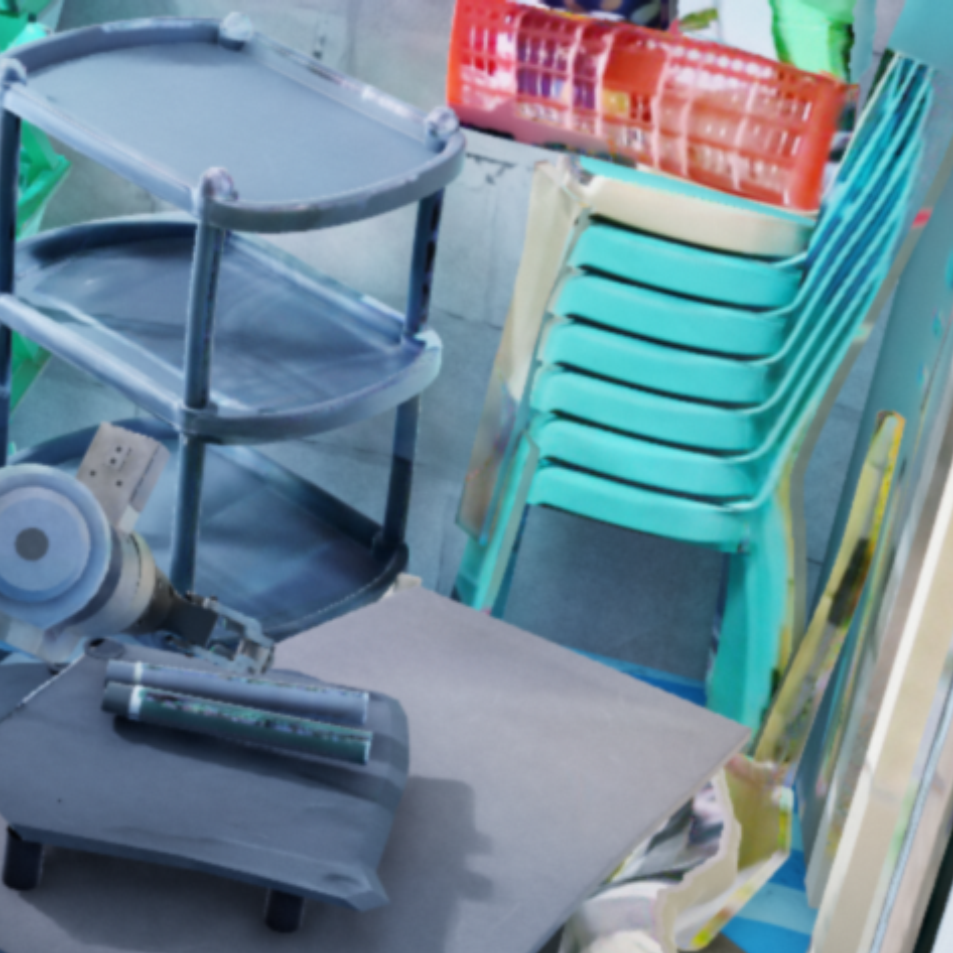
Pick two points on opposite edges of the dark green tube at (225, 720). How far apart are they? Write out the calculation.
Actual span ≈ 20.3 cm
Opposite edges: (103, 696), (368, 749)
Apparent span = sqrt((368 - 103)^2 + (749 - 696)^2) = 270 px
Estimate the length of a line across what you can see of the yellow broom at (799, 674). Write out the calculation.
Actual span ≈ 54.9 cm
Opposite edges: (718, 932), (882, 411)
Apparent span = sqrt((882 - 718)^2 + (932 - 411)^2) = 546 px
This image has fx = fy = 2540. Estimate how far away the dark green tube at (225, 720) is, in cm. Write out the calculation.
Distance = focal length * actual span / apparent span = 2540 * 20.3 / 270 = 191.0 cm
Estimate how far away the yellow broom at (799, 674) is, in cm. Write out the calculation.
Distance = focal length * actual span / apparent span = 2540 * 54.9 / 546 = 255.4 cm
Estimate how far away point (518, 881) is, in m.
1.92
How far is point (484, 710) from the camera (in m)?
2.13
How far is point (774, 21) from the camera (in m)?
2.35
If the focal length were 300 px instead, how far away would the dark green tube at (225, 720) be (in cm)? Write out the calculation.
Distance = focal length * actual span / apparent span = 300 * 20.3 / 270 = 22.6 cm
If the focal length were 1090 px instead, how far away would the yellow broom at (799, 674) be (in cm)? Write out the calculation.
Distance = focal length * actual span / apparent span = 1090 * 54.9 / 546 = 109.6 cm
